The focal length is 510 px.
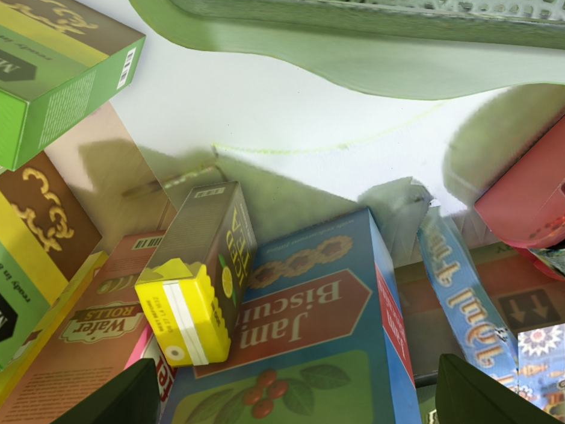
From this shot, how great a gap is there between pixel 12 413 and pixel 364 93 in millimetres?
241

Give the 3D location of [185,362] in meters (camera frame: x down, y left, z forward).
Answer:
(0.091, 0.059, 0.310)

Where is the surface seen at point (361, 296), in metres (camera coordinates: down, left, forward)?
(0.050, -0.046, 0.301)

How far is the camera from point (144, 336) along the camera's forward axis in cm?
30.2

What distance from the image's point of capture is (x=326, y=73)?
0.165 m

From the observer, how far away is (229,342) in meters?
0.315

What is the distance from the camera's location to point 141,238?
0.409 meters

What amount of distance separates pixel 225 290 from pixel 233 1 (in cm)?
19.4

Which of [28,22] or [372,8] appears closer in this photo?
[372,8]

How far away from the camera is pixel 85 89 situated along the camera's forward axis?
26.9cm

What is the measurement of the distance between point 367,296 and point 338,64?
169 millimetres

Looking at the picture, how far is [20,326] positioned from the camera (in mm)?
319

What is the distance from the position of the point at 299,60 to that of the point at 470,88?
56 millimetres

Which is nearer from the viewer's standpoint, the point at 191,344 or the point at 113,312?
the point at 191,344

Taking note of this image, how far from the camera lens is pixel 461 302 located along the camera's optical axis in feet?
1.041

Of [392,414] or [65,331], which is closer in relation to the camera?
[392,414]

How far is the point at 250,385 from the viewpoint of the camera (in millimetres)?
282
